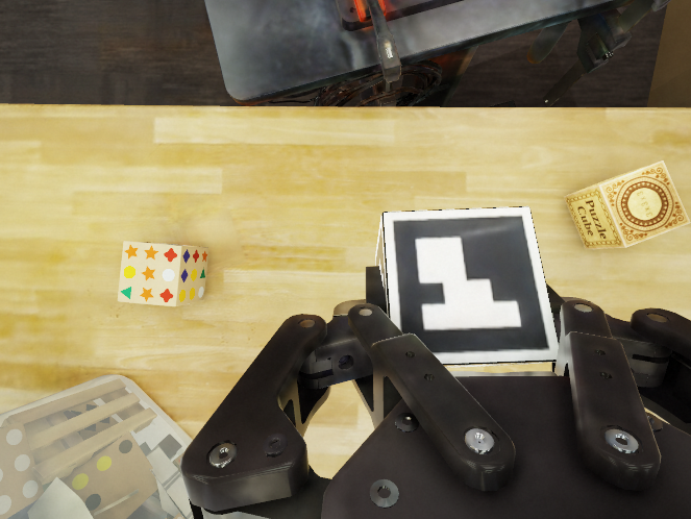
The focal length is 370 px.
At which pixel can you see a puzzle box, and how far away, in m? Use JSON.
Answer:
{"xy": [622, 220], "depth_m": 0.311}

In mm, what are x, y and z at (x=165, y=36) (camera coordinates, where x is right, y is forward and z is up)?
(-569, 1160, 705)

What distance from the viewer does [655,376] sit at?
111 mm

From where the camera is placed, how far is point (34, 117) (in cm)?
41.5

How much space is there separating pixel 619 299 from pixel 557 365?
0.332m

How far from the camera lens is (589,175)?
371 mm

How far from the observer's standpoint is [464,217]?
0.443ft

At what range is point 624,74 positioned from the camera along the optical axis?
1057mm

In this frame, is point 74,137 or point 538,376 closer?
point 538,376

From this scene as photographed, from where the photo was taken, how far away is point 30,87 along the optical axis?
1194mm

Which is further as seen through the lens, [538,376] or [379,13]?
[379,13]

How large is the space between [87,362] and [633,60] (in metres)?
1.472

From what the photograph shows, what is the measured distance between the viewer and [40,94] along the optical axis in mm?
1192

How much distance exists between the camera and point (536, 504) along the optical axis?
2.53 inches

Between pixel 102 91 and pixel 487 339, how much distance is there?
4.750ft

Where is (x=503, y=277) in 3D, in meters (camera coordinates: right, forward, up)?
(0.055, 0.128, -0.006)

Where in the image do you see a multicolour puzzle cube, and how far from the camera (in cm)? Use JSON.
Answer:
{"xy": [179, 265], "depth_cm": 34.4}

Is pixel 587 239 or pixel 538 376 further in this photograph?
pixel 587 239

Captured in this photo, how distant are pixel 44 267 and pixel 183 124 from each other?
0.219 m
